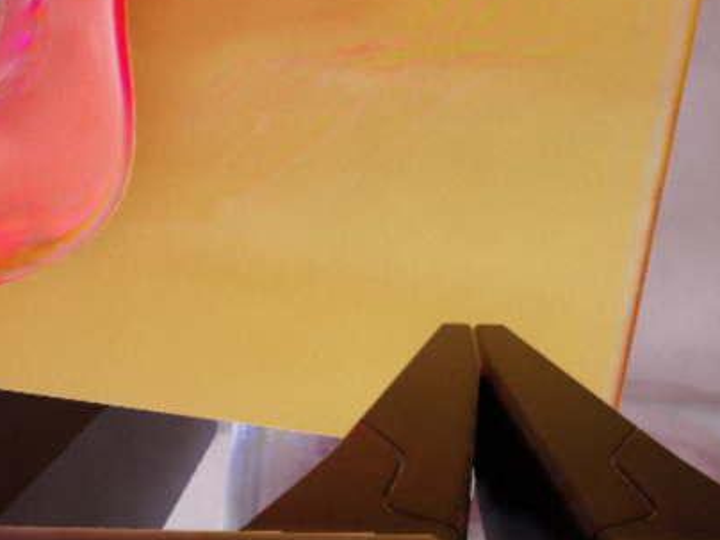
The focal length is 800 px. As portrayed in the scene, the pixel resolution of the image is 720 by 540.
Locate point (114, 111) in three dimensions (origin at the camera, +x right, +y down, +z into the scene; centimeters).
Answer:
(-3.8, -2.4, 12.5)

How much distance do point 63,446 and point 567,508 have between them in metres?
0.356

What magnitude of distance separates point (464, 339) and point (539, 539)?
1.24 inches

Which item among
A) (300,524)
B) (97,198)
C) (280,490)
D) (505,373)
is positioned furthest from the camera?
(280,490)

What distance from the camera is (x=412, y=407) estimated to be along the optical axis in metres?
0.078

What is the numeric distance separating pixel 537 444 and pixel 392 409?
0.048ft

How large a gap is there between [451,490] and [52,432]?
369 millimetres

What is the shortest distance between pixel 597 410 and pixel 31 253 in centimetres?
9.1

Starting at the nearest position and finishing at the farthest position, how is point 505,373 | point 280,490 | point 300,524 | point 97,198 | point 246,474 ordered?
point 300,524 < point 505,373 < point 97,198 < point 280,490 < point 246,474

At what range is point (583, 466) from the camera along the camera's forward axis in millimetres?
66

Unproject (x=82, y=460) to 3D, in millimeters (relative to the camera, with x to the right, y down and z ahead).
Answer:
(-134, 92, 402)

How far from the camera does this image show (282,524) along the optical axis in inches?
2.28

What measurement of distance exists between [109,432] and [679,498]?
412 millimetres

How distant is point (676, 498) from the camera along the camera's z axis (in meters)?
0.061

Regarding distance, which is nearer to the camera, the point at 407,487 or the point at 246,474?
the point at 407,487

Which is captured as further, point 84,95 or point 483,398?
point 84,95

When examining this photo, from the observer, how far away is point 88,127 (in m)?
0.139

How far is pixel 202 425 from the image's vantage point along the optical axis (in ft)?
2.186

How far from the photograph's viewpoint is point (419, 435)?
0.072 m

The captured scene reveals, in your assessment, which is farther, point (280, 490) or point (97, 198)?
point (280, 490)

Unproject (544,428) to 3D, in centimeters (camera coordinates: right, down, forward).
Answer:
(1.7, 1.5, 7.3)

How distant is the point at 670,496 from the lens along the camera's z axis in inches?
2.42

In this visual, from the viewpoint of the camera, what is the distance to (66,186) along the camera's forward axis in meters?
0.137
